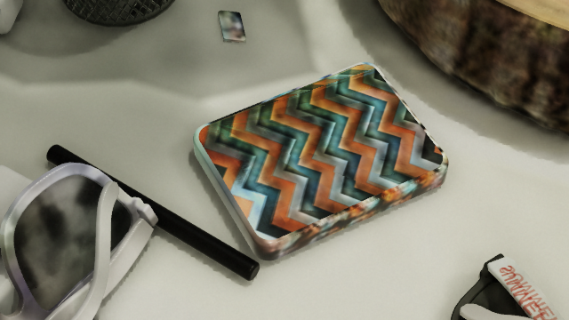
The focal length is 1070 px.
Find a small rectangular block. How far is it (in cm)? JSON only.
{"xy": [230, 28], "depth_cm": 59.4}
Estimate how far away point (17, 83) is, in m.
0.57
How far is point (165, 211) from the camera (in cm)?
51.1
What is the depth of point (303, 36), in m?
0.59
